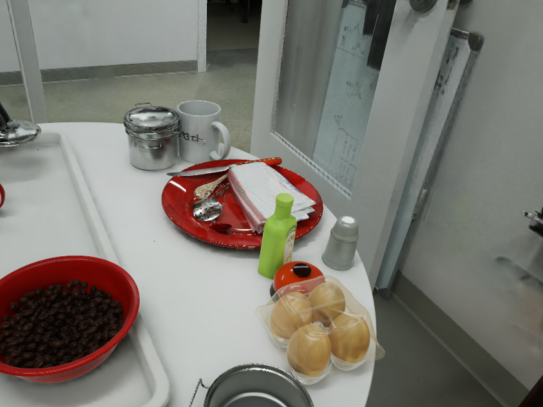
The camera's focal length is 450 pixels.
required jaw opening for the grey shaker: 1.5 inches
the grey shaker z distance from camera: 23.9 inches
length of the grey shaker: 3.1 inches
